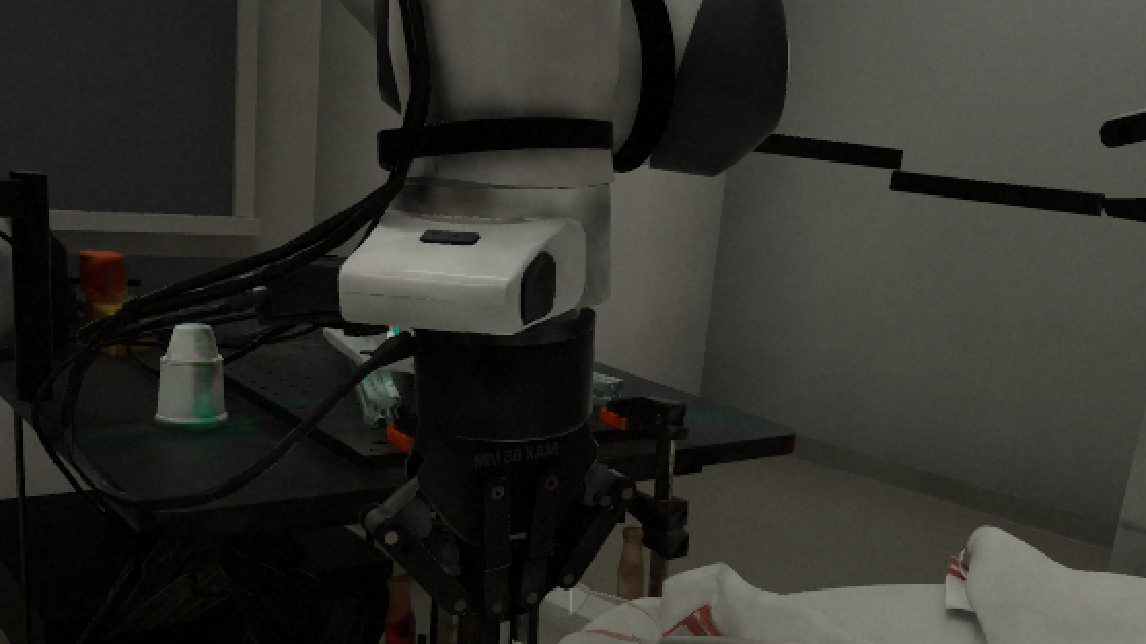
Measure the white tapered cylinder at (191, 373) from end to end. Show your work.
True size ≈ 8.2 cm
Opposite edges: (191, 323), (191, 430)
Size in the image = 430 - 323 = 107 px
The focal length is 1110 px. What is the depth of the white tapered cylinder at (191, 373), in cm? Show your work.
Depth = focal length * true size / size in the image = 1110 * 8.2 / 107 = 85.1 cm
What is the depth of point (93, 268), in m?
1.05
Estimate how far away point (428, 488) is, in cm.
45.1
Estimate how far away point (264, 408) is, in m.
0.93
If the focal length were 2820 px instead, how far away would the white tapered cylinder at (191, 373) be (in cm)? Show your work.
Depth = focal length * true size / size in the image = 2820 * 8.2 / 107 = 216.1 cm
